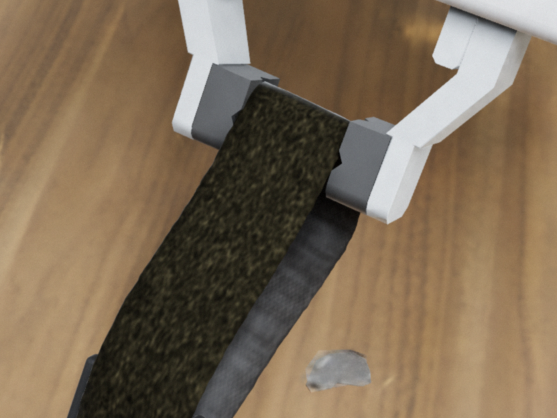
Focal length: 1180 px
Find the distance between the spot at pixel (206, 215) and the spot at pixel (75, 276). [cm] Round it.

approx 19 centimeters

How distant is the spot at pixel (85, 123) from the spot at pixel (516, 267)? [cm] Round it.

Straight line: 18 centimeters.

Which sits closer to the camera, the spot at pixel (206, 215) or the spot at pixel (85, 123), in this frame?

The spot at pixel (206, 215) is the nearer one.

The spot at pixel (322, 276) and the spot at pixel (352, 340): which of them is farther from the lens?

The spot at pixel (352, 340) is the farther one.

What's the z-distance of the spot at pixel (75, 276) from the camera? [cm] Round it.

Looks like 43 centimeters.

Camera-to-spot at pixel (531, 233) range? [cm] Round it.

About 45 centimeters from the camera.

I need to know: is the spot at pixel (516, 267) over 60 centimeters from the camera?

nope

